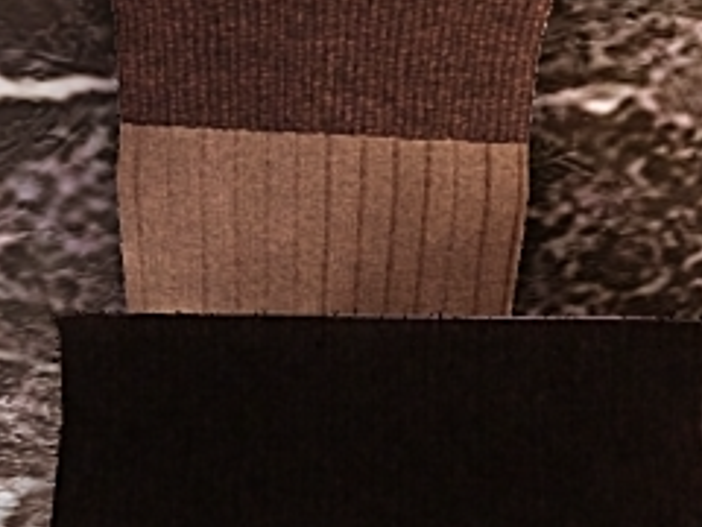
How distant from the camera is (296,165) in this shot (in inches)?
5.45

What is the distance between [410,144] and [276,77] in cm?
2.6

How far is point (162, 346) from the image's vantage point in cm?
8.2

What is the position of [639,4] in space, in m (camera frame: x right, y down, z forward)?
(0.049, -0.043, 0.134)

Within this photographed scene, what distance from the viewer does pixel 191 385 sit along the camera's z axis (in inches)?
3.16

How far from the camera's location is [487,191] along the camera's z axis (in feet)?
0.460

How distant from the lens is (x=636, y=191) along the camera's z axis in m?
0.144

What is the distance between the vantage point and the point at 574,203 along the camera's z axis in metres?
0.145

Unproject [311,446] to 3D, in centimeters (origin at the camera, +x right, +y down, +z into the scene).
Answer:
(-0.4, 1.9, 7.8)

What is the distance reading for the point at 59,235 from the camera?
0.482ft

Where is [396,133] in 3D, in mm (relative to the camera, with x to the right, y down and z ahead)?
(8, -22, 137)

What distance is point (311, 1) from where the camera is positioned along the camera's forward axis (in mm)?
129

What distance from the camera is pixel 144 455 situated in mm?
78
